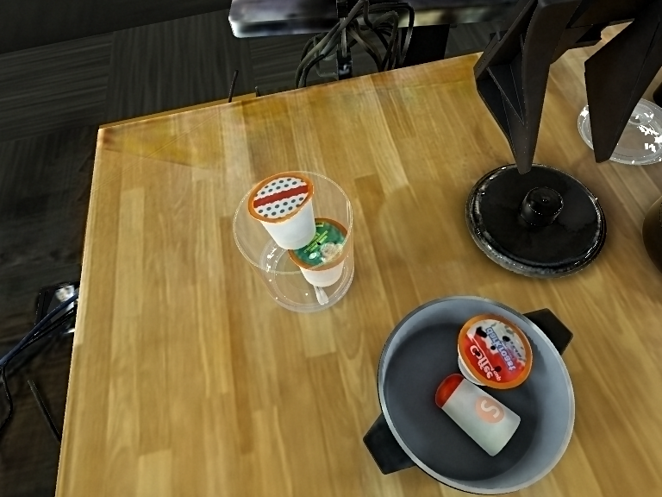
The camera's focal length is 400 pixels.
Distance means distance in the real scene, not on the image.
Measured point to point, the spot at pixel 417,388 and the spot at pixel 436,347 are 1.5 in apart.
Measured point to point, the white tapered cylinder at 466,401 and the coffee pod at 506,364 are 1.5 in apart.
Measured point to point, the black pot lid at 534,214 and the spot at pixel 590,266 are 2.8 in apart.
